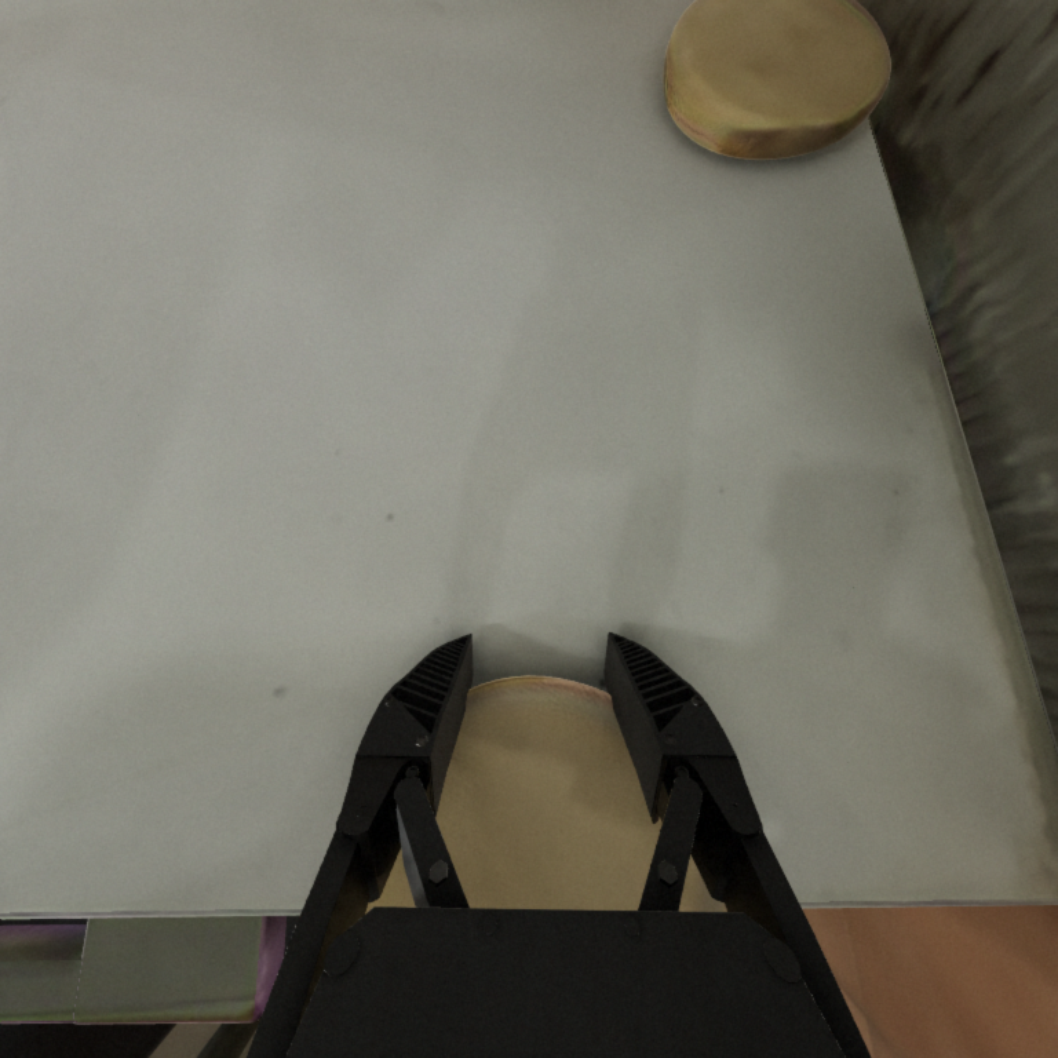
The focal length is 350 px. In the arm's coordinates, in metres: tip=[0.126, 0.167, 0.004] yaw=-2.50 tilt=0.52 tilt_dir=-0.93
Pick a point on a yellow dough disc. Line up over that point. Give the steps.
Yellow dough disc: pixel (768, 68)
Going straight down, the gripper lands at: (536, 633)
Gap right in the image ~ 0.151 m
Gap up in the image ~ 0.363 m
Image right, in the arm's axes = (cos(yaw), sin(yaw)) = (cos(-2.50), sin(-2.50)) = (-0.801, -0.598)
Image up, in the arm's axes = (-sin(yaw), cos(yaw)) = (0.598, -0.801)
Move = gap right * image right + gap up * image up = 0.151 * (-0.801, -0.598) + 0.363 * (0.598, -0.801) = (0.096, -0.381) m
Target = tip + move = (0.126, 0.167) + (0.096, -0.381) = (0.222, -0.214) m
Distance to move = sqrt(0.096**2 + (-0.381)**2) = 0.393 m
Already lined up (within 0.02 m)? 0.393 >= 0.02, so no
